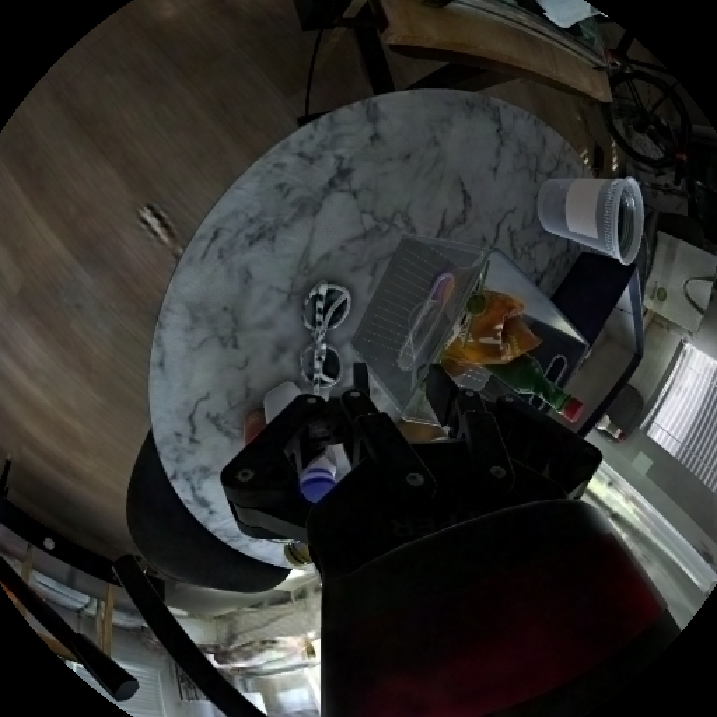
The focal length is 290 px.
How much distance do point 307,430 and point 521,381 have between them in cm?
28.1

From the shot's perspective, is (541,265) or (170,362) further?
(541,265)

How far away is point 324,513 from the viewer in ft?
0.22

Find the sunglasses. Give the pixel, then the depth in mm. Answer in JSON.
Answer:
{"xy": [311, 360], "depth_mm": 312}

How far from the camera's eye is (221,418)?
0.31m

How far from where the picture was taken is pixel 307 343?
0.31 meters

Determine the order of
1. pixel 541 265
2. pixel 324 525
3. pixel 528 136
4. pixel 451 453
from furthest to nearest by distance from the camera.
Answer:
1. pixel 541 265
2. pixel 528 136
3. pixel 451 453
4. pixel 324 525

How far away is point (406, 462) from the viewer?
0.256 feet

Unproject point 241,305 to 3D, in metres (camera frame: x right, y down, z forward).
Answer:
(-0.113, -0.051, 0.264)

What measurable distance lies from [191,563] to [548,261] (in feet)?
2.71

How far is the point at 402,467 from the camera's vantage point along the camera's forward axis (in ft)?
0.25

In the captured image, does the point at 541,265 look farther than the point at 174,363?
Yes

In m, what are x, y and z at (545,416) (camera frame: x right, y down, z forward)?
(0.081, 0.025, 0.107)

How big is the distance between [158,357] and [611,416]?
6.827 feet

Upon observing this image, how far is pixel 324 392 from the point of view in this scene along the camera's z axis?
0.34m

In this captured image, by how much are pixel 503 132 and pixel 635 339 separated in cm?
50.3

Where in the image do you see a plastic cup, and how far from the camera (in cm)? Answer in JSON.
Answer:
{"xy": [572, 216], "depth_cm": 27.2}

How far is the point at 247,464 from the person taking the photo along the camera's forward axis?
0.08 meters

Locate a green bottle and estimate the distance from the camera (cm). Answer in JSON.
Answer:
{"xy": [524, 380], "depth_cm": 30.0}

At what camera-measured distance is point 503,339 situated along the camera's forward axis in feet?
0.97
